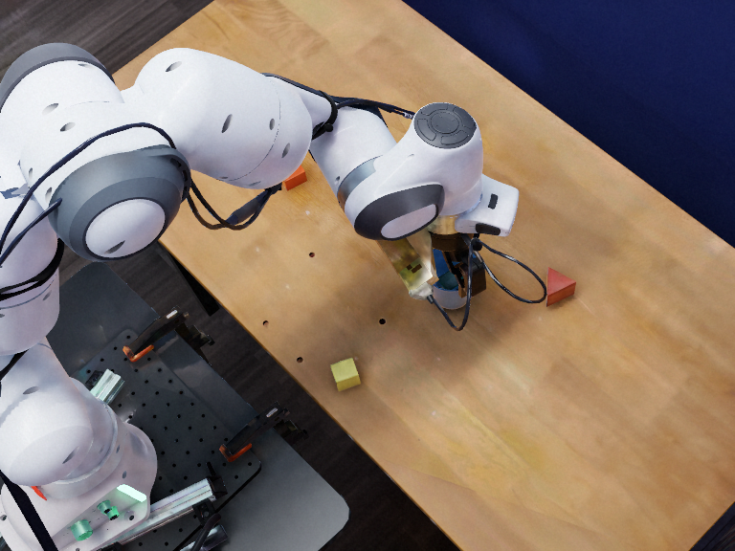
In this image, the depth of the red triangular block at pixel (557, 285) is roughly 1.45 metres.
The distance from the camera to the yellow box at pixel (347, 377) is 1.43 metres.
The estimated depth of the surface at (299, 23) from the camera is 1.77 metres.
Between the surface at (567, 518) and the surface at (31, 338), the one that comes first in depth is the surface at (31, 338).
In this image, the depth of the surface at (725, 128) is roughly 1.59 metres.
